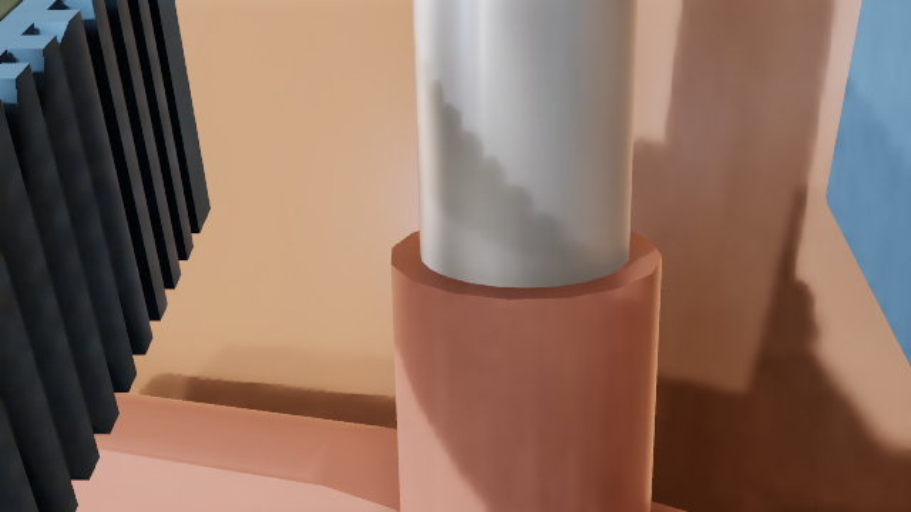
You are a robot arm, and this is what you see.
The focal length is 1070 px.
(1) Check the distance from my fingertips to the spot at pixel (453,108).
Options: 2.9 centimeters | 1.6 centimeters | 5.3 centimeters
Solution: 1.6 centimeters
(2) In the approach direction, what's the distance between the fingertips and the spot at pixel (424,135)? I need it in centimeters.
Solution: 1.5 centimeters.
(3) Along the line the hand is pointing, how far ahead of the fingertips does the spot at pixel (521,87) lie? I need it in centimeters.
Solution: 1.0 centimeters.
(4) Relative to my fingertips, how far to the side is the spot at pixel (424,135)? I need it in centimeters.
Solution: Left 0.7 centimeters.
